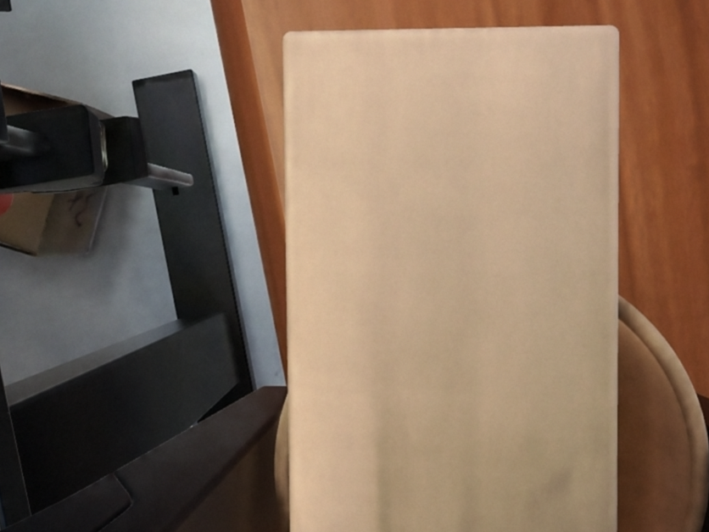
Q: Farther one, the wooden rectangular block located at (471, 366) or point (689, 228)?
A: Point (689, 228)
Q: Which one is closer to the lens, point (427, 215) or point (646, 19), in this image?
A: Point (427, 215)
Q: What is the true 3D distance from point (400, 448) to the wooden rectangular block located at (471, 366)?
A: 1.0 cm
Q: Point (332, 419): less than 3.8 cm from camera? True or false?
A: False
